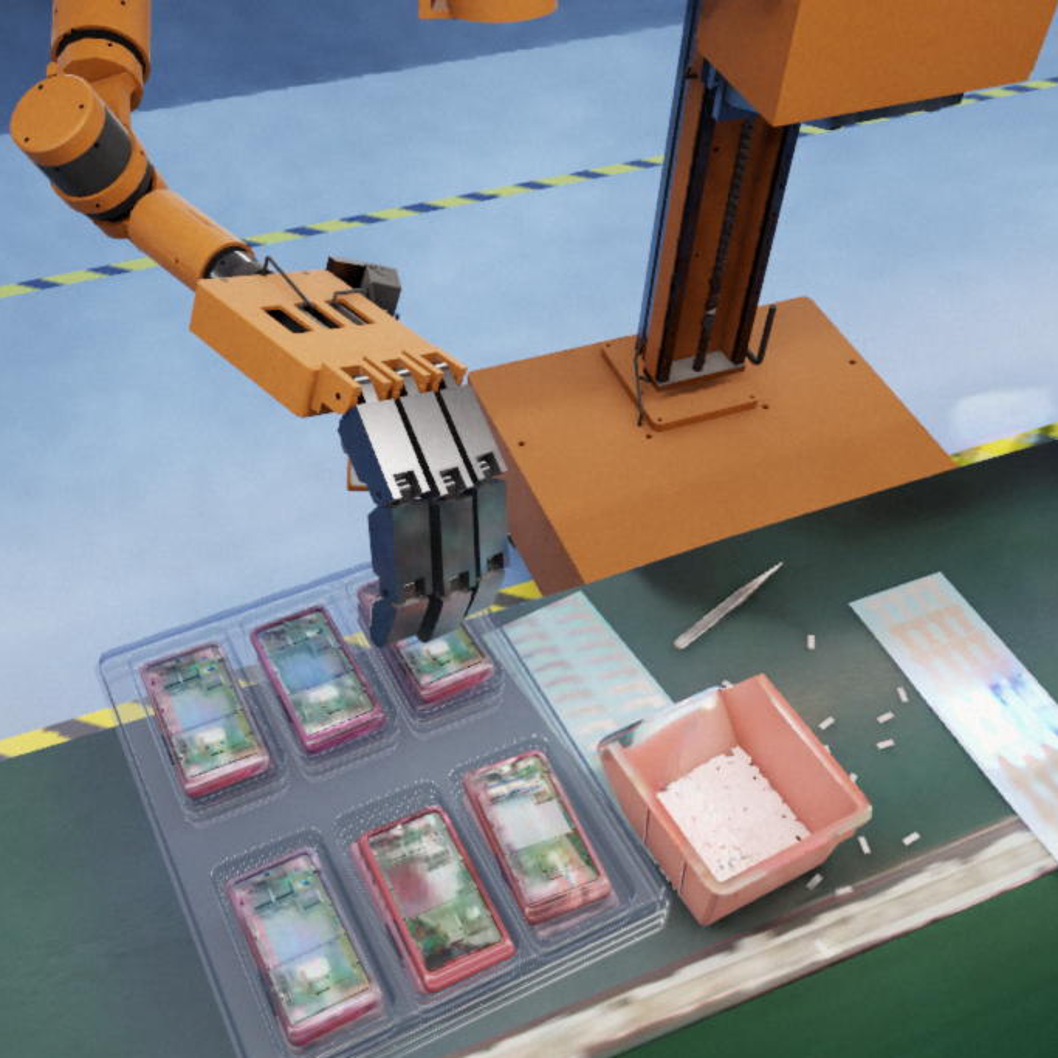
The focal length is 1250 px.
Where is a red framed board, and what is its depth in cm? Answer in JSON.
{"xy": [510, 803], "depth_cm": 88.2}
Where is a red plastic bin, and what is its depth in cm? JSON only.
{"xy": [663, 748], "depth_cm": 94.1}
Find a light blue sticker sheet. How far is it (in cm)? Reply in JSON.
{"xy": [1012, 719], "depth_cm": 99.7}
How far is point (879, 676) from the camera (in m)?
1.022
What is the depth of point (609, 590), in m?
1.067
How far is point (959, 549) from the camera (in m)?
1.118
